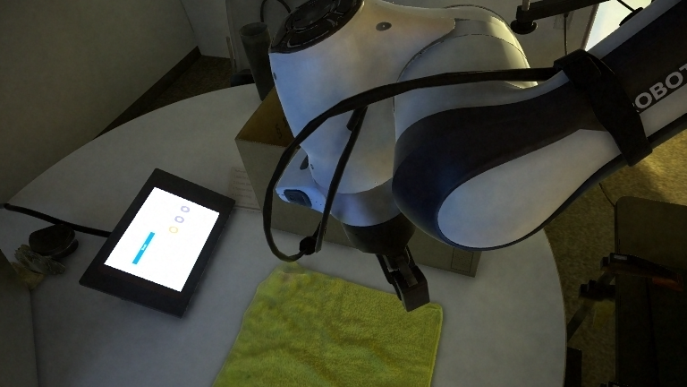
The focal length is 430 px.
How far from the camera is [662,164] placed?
6.177ft

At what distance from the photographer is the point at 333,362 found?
29.20 inches

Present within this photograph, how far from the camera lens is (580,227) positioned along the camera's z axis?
1.72 m

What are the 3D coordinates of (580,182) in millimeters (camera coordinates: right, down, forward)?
(123, -6, 222)

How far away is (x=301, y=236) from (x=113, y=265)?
37.5 centimetres

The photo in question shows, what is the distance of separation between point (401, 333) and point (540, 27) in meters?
1.84

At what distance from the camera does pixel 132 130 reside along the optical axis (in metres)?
1.29

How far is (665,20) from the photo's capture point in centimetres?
17.9

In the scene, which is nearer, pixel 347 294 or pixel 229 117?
pixel 347 294

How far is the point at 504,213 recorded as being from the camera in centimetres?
22.3

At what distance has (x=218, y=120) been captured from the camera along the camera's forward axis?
1274mm

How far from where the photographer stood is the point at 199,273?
2.917 ft

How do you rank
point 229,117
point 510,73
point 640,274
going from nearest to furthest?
1. point 510,73
2. point 640,274
3. point 229,117

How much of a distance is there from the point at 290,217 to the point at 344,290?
0.637 feet

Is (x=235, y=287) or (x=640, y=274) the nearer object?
(x=640, y=274)

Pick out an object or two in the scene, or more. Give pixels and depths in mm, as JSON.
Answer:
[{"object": "black tablet", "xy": [156, 228], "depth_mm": 906}]

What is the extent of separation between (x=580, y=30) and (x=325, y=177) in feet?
6.90

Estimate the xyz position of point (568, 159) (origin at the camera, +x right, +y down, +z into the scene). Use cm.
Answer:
(11.0, -1.7, 20.9)
